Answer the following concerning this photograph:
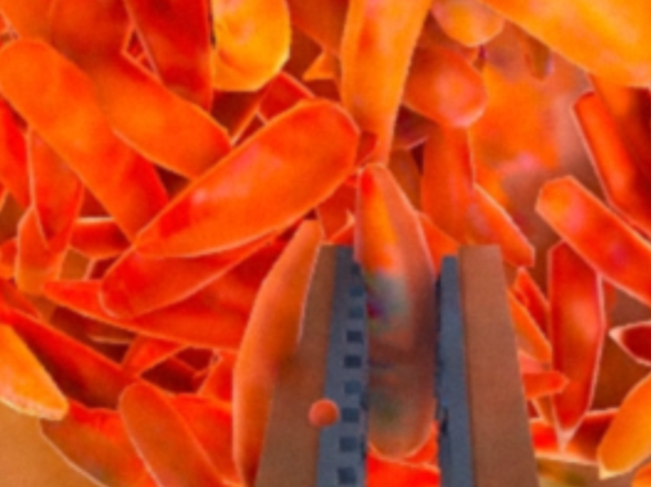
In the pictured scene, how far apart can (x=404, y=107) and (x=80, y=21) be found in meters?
0.05

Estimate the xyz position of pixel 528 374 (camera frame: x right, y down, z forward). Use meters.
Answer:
(0.037, 0.024, 0.168)

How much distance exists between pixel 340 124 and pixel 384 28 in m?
0.02

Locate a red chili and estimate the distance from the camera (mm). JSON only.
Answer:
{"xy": [449, 191], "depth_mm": 154}

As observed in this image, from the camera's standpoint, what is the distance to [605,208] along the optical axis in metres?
0.17

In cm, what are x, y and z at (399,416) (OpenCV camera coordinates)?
(1.1, 2.4, 13.4)

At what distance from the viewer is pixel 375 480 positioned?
171 millimetres

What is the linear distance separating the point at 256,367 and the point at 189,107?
58 mm

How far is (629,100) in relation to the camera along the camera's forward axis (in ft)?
0.50

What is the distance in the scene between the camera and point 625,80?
12.2 cm

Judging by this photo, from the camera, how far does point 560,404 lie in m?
0.17

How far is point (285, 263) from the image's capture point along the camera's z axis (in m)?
0.11

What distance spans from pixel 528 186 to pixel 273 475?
0.09 metres

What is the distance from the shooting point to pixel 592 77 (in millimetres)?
156

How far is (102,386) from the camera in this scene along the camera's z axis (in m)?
0.19
